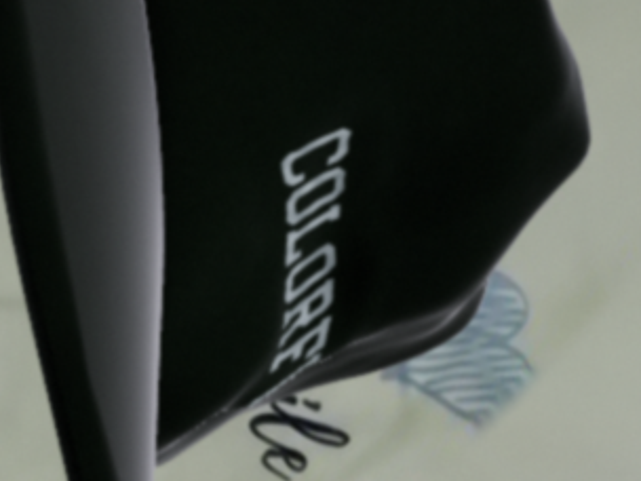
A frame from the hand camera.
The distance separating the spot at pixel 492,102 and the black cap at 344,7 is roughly 43 mm.
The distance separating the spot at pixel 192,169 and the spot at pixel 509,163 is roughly 77 mm.
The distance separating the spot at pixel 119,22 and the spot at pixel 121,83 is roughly 11 mm.
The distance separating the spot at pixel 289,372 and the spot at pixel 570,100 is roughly 86 mm.
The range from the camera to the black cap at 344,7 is 148 mm.
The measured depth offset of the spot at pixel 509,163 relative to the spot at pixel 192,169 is 47 mm.
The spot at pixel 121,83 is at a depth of 97 mm.
